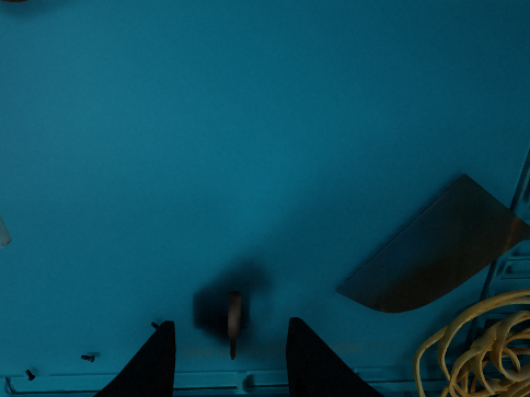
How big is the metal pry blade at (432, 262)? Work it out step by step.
Physical span ≈ 4.5 cm
Endpoints: (379, 311), (500, 201)
Span in pixels = √((500 − 379)² + (311 − 201)²) = 164 px
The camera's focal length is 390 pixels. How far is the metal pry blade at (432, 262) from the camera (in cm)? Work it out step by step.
Depth = focal length × physical span / span in pixels = 390 × 4.5 / 164 = 10.7 cm
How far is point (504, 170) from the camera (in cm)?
10.3
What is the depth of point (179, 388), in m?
0.14
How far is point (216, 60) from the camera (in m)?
0.09
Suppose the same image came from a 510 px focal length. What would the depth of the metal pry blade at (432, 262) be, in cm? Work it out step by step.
Depth = focal length × physical span / span in pixels = 510 × 4.5 / 164 = 14.0 cm
